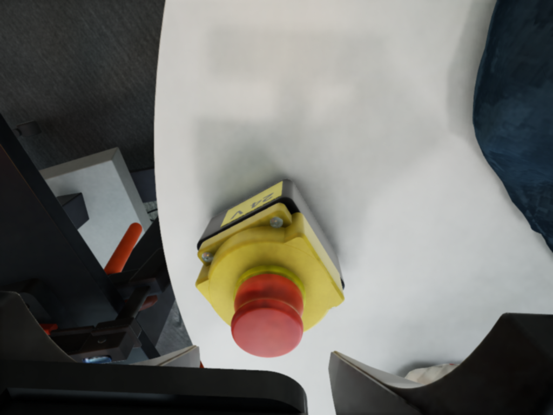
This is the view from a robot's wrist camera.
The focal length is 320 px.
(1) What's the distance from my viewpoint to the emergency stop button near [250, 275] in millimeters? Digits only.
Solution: 172
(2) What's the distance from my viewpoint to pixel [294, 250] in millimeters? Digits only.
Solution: 171
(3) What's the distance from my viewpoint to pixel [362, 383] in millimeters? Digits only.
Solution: 100
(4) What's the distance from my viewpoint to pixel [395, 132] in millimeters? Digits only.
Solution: 202
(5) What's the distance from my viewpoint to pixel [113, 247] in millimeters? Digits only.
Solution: 1006
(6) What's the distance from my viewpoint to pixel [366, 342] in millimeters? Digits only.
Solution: 282
